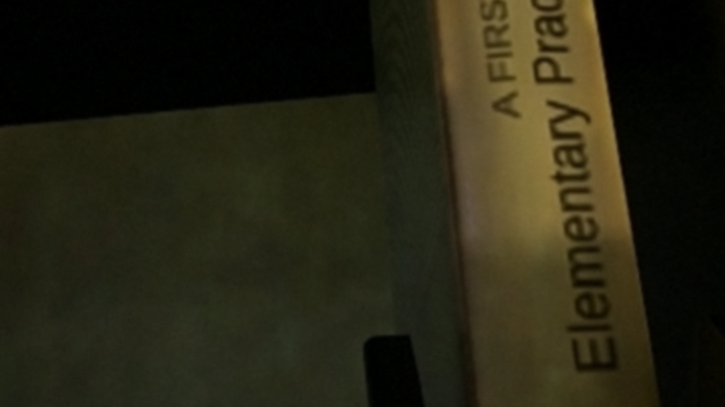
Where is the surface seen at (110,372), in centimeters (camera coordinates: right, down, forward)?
(-12.8, 8.6, 56.1)

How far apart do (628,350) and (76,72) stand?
431 mm

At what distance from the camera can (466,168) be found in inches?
6.72

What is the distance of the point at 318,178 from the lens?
591 mm

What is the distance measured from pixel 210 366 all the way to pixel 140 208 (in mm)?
96

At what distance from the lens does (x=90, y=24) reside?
502mm

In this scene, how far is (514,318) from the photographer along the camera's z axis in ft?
0.529

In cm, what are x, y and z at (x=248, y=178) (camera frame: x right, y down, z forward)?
(-6.1, -1.3, 59.4)

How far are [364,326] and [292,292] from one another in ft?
0.136

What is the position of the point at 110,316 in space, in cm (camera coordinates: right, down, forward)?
(-13.0, 5.9, 57.2)

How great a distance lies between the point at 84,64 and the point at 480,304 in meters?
0.412

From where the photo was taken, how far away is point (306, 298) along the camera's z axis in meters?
0.567

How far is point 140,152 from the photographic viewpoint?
1.983 feet

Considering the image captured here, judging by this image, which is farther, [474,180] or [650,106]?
[650,106]

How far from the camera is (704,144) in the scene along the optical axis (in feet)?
0.794

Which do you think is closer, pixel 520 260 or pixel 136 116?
pixel 520 260

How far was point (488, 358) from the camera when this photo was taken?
0.525ft

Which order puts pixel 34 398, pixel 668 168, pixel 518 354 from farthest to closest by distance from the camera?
pixel 34 398, pixel 668 168, pixel 518 354

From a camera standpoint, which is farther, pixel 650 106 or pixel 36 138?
pixel 36 138

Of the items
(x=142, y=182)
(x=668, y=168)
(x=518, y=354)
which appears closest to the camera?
(x=518, y=354)

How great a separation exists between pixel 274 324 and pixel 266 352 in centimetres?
1.5

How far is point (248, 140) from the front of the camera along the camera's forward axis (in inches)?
23.70
